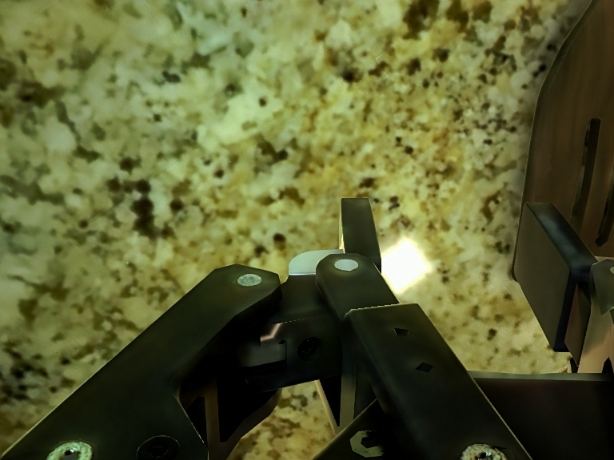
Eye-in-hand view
Q: Which of the surface at 302,220 or the surface at 200,291 is the shorter distance from the camera?
[A] the surface at 200,291 [B] the surface at 302,220
A: A
Q: How far apart are the surface at 261,53 and the surface at 200,291 in real space, point to point?
[A] 14.0 centimeters [B] 6.5 centimeters [C] 30.4 centimeters
A: A
Q: Give me the depth of the surface at 193,99.
[A] 71.7 centimeters [B] 41.1 centimeters [C] 23.6 centimeters [D] 125.1 centimeters
A: C
Q: Is it more than 10 centimeters from the camera to the surface at 433,7?
[A] Yes [B] No
A: A
Q: Range to the surface at 494,175?
[A] 68.4 centimeters [B] 42.5 centimeters [C] 26.4 centimeters [D] 110.0 centimeters
A: C
Q: What distance is the surface at 261,53 from the camera at?
[A] 36.6 centimeters [B] 23.4 centimeters
A: B
